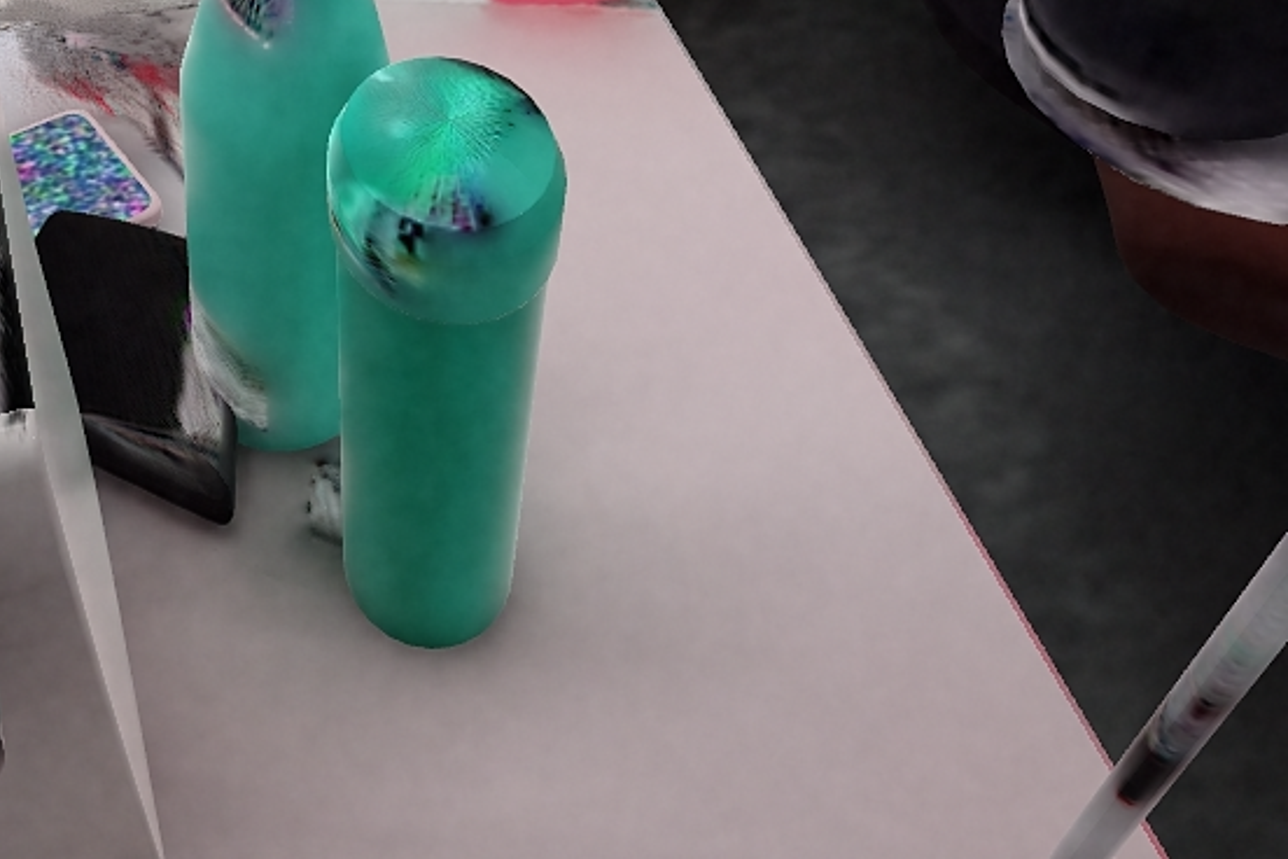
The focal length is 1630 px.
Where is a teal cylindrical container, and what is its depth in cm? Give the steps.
Location: (437, 575)
Opposite edges: (340, 443), (524, 465)
Span in the image = sqrt((524 - 340)^2 + (465 - 443)^2) = 185 px
Real span ≈ 5.8 cm
Distance = focal length * real span / span in the image = 1630 * 5.8 / 185 = 51.1 cm
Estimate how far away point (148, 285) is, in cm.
62.1
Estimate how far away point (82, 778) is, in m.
0.427
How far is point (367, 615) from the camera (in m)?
0.564
